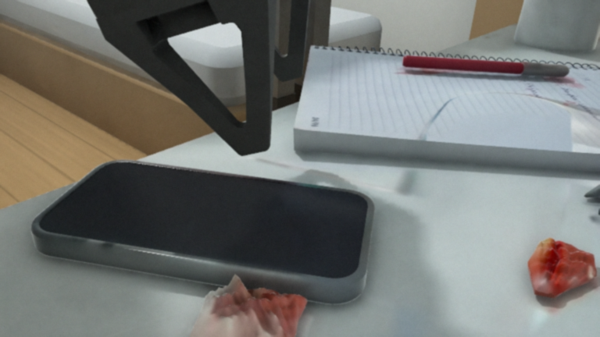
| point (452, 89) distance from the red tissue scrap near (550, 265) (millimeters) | 223 |
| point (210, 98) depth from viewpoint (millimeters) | 213 |
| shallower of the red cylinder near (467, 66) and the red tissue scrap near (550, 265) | red tissue scrap |
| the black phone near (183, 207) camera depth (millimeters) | 246 |
